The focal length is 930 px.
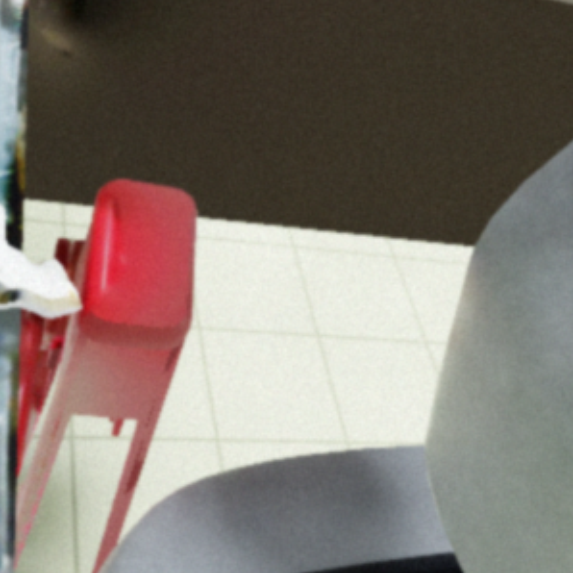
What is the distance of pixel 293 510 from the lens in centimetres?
87.9

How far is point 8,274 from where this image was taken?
1.037 ft

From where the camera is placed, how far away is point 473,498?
1.322 feet

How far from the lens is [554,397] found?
13.00 inches

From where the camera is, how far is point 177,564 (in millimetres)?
820

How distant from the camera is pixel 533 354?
33.9 centimetres

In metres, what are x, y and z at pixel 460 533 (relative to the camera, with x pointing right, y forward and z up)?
(0.077, 0.423, -0.109)

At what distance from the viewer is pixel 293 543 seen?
2.786ft

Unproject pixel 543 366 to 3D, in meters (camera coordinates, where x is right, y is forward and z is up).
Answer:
(0.091, 0.334, -0.028)

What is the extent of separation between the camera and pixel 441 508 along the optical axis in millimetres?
442

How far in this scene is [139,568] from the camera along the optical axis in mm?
820

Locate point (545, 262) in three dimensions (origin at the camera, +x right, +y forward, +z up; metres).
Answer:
(0.094, 0.341, 0.009)
